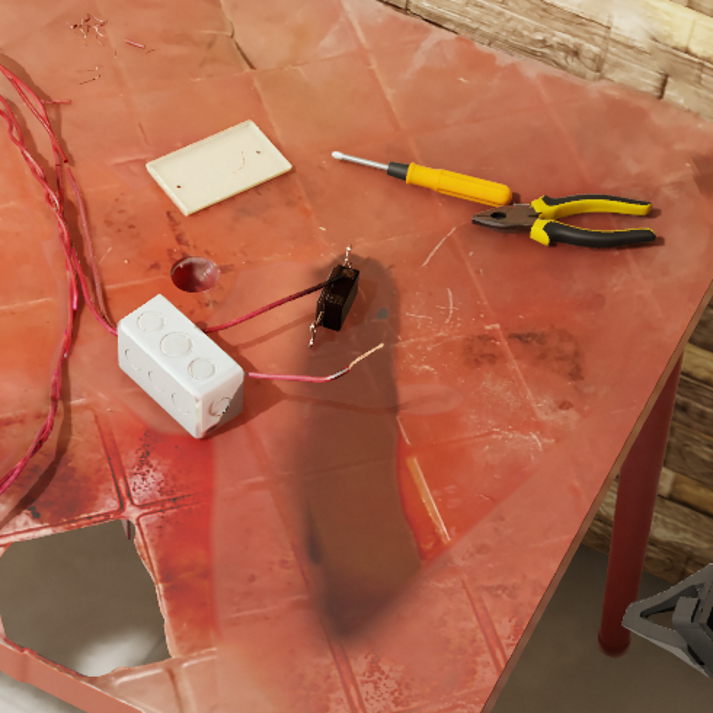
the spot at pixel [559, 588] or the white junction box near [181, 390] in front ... white junction box near [181, 390]
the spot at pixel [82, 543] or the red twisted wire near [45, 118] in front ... red twisted wire near [45, 118]
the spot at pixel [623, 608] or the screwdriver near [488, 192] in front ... screwdriver near [488, 192]
